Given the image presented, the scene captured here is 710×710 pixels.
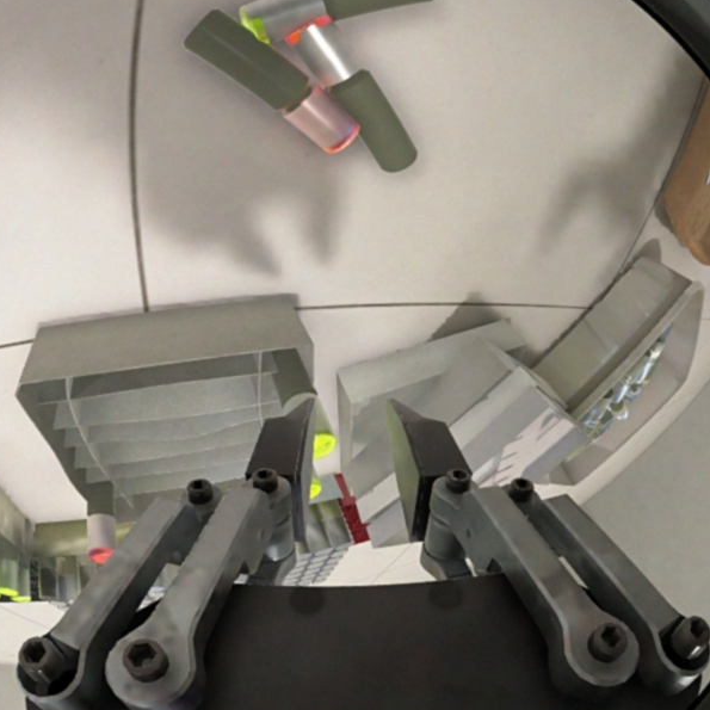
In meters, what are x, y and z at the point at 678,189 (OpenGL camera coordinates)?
(0.300, 0.162, -0.241)

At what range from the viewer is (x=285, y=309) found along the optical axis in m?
0.196

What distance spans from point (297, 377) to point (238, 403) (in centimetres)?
4.2

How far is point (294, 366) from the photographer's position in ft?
0.643

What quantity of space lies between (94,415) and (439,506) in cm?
18.6

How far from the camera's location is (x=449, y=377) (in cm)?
25.1

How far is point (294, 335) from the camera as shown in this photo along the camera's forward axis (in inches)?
7.09

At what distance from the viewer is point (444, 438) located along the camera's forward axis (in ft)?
0.310

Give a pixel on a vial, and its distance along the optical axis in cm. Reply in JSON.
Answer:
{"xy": [358, 102], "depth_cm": 13.0}

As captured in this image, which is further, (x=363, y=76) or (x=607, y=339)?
(x=607, y=339)

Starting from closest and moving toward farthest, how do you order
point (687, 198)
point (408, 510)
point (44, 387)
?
point (408, 510)
point (44, 387)
point (687, 198)

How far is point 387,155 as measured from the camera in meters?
0.153

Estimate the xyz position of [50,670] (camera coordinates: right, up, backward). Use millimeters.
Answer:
(-32, -32, -20)

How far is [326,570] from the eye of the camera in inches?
14.30

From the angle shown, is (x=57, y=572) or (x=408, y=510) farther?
(x=57, y=572)

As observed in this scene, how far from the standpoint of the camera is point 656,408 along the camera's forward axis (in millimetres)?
514

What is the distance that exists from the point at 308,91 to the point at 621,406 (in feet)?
1.465

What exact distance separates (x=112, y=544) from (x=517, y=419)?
0.253 m
